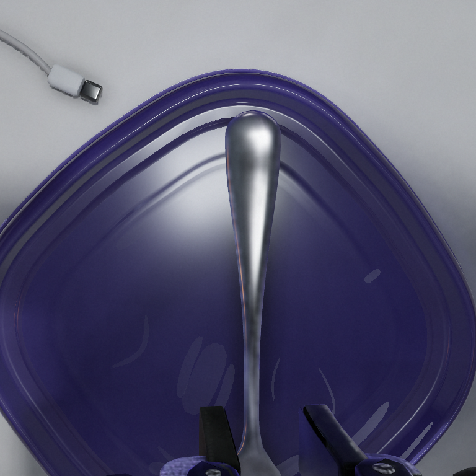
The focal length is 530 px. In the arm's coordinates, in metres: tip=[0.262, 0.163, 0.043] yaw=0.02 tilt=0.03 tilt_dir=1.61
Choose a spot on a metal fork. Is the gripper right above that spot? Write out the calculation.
Metal fork: at (250, 199)
Going straight down, the gripper lands at: (240, 389)
Offset right in the picture ≈ 0.002 m
Offset up in the picture ≈ 0.072 m
Picture right, in the arm's axes = (cos(yaw), sin(yaw)) = (cos(0.02), sin(0.02)) = (1.000, 0.020)
Picture up, in the arm's axes = (-sin(yaw), cos(yaw)) = (-0.020, 1.000)
Move = offset right × picture right + offset up × picture up = 0.002 × (1.000, 0.020) + 0.072 × (-0.020, 1.000) = (0.001, 0.072) m
Goal = tip + move = (0.262, 0.163) + (0.001, 0.072) = (0.263, 0.235) m
Length of the move = √(0.001² + 0.072²) = 0.072 m
Lined up (within 0.02 m)? 0.072 ≥ 0.02, so no
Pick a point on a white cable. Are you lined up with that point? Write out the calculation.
White cable: at (68, 83)
Going straight down, the gripper lands at: (240, 389)
Offset right in the picture ≈ -0.063 m
Offset up in the picture ≈ 0.112 m
Picture right, in the arm's axes = (cos(yaw), sin(yaw)) = (cos(0.02), sin(0.02)) = (1.000, 0.020)
Picture up, in the arm's axes = (-sin(yaw), cos(yaw)) = (-0.020, 1.000)
Move = offset right × picture right + offset up × picture up = -0.063 × (1.000, 0.020) + 0.112 × (-0.020, 1.000) = (-0.065, 0.111) m
Goal = tip + move = (0.262, 0.163) + (-0.065, 0.111) = (0.197, 0.274) m
Length of the move = √((-0.065)² + 0.111²) = 0.129 m
Lined up (within 0.02 m)? 0.129 ≥ 0.02, so no
